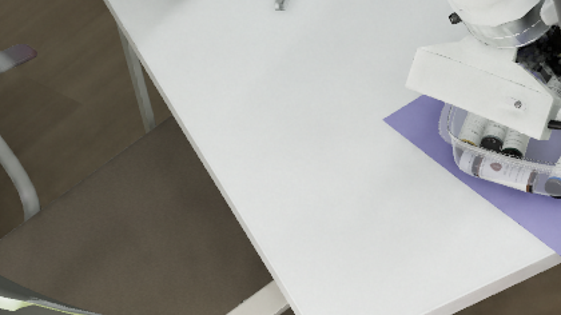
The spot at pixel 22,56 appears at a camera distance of 1.4 m.
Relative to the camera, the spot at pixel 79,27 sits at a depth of 2.6 m.
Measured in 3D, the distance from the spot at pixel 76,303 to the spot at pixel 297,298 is 0.5 m.
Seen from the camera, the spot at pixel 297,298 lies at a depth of 1.0 m.
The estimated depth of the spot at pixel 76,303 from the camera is 1.4 m.
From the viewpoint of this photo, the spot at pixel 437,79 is 0.9 m away.
